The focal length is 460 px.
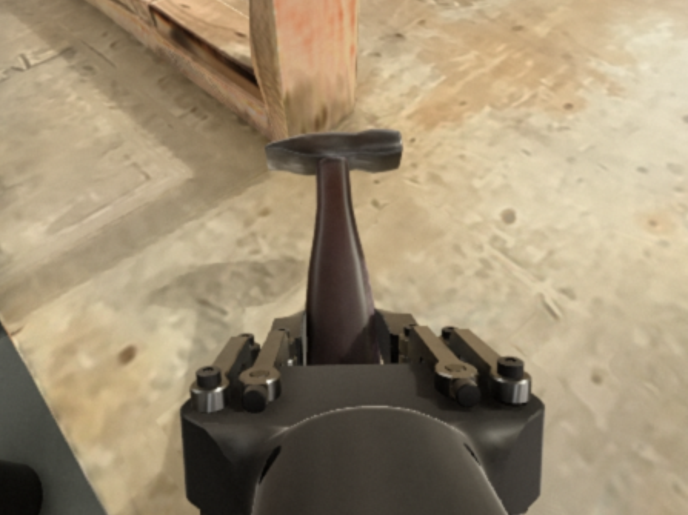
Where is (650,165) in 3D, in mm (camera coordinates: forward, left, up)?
(364, -230, 71)

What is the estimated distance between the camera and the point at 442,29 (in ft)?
1.447

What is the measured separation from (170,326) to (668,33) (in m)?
0.507

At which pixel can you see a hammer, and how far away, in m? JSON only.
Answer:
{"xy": [347, 331], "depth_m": 0.214}

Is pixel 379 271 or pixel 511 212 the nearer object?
pixel 379 271

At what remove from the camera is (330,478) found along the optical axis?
73 millimetres

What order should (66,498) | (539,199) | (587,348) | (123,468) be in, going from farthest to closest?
(66,498) → (539,199) → (587,348) → (123,468)

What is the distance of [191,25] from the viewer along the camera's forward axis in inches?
14.27

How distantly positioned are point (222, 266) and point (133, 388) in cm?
9.4

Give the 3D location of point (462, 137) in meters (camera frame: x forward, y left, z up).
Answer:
(0.374, -0.094, 0.097)

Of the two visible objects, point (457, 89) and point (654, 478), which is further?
point (457, 89)

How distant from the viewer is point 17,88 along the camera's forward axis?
39.3cm

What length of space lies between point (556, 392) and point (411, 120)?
0.228m

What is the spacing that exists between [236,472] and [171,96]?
37.0 centimetres

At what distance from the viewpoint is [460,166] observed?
35.9 cm

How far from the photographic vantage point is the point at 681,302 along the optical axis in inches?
12.15

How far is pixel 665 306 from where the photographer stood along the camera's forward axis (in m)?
0.307

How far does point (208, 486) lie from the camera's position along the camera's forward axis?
11.0 centimetres
